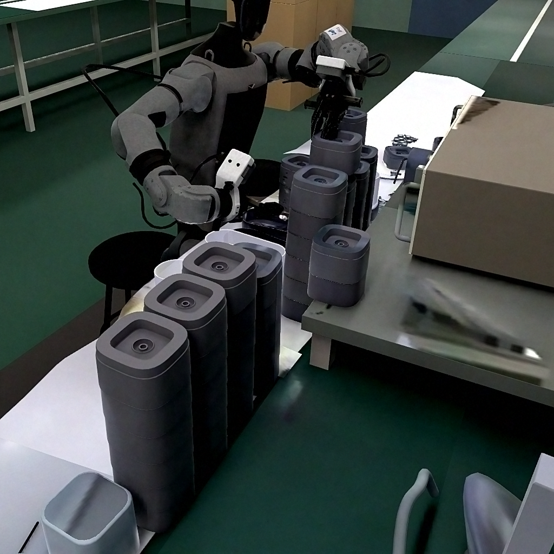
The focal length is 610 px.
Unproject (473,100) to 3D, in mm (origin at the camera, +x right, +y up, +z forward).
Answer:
(402, 362, 1257)

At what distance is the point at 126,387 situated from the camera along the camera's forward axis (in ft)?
1.909

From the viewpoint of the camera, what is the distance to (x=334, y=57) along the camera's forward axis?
3.513 feet

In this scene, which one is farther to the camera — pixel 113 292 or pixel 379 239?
pixel 113 292

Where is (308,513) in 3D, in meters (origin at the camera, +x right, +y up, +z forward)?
(0.037, -0.285, 0.738)

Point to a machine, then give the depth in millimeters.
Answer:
(494, 168), 945 millimeters

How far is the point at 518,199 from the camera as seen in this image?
0.896 meters

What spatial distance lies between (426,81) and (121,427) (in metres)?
2.185

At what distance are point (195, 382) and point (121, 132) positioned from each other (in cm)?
52.6

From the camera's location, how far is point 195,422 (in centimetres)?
71.3

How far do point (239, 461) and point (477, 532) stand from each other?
0.993ft

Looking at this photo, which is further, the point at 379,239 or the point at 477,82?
the point at 477,82

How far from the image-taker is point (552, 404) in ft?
2.563

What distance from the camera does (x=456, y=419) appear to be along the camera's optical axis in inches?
34.64

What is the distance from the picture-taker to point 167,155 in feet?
3.344

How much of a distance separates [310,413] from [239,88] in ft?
2.289

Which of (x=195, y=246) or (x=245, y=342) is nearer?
(x=245, y=342)

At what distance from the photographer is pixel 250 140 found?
4.528 ft
